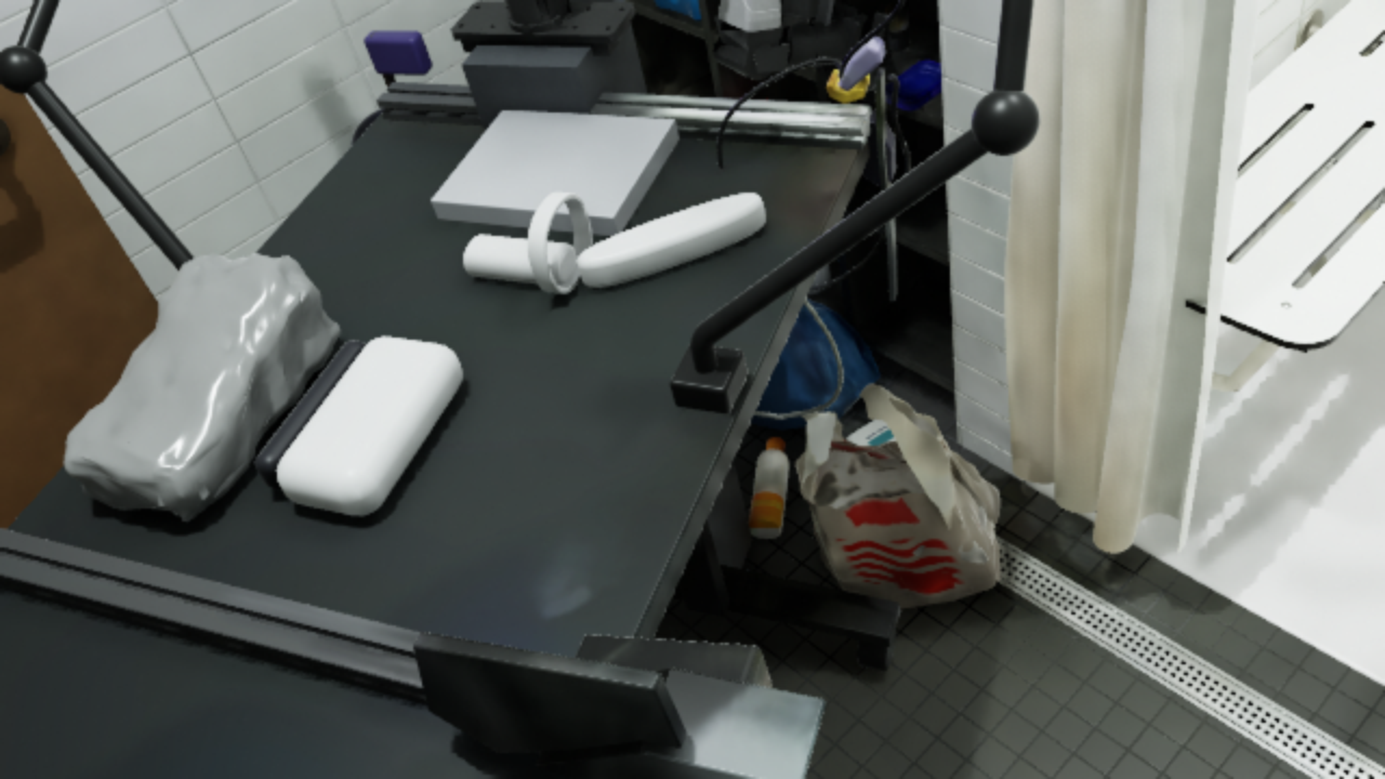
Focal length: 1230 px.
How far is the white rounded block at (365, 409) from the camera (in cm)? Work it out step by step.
Physical span ≈ 16.9 cm
Opposite edges: (304, 503), (412, 339)
Span in the image = √((412 - 304)² + (503 - 339)²) = 196 px
Distance = focal length × physical span / span in the image = 1230 × 16.9 / 196 = 106.1 cm
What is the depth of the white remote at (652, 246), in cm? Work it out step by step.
Physical span ≈ 18.2 cm
Opposite edges: (580, 272), (763, 208)
Span in the image = √((763 - 580)² + (272 - 208)²) = 194 px
Distance = focal length × physical span / span in the image = 1230 × 18.2 / 194 = 115.4 cm
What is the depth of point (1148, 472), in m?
1.780
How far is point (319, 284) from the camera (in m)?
1.233
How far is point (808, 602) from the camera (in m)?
1.832
